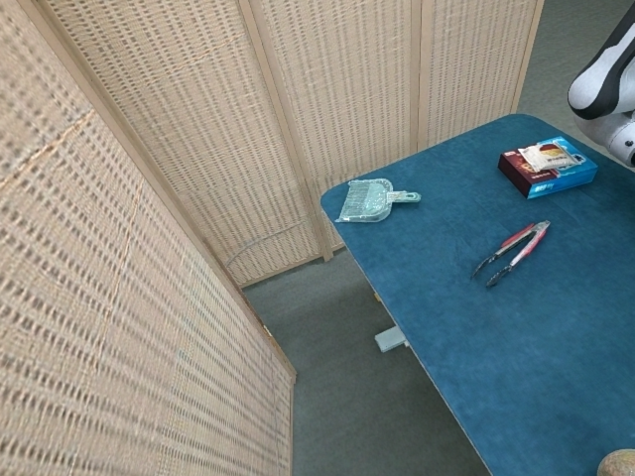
> What's the range from the camera to the light green dustpan near column 365, row 204 (millimeters)?
937 millimetres
> does the white packaged snack near column 539, row 162 sit closer to the lens than point column 109, row 332 does
no
> Say whether point column 300, row 191 is located less than 600 millimetres from the camera that shot this.
no
> camera to point column 72, row 461 distance pls
In millimeters, please.
389 millimetres
> i need the depth for point column 428, row 4
In millimeters, please.
1148 millimetres
> Judge whether point column 77, row 391 lies more than 700 millimetres away from the camera.
no
> So how far away from us is point column 257, row 60 in this picture (millimeters)?
1045 millimetres
> Distance, point column 300, row 191 to the light green dustpan near column 365, row 204 (millimeters)?
558 millimetres
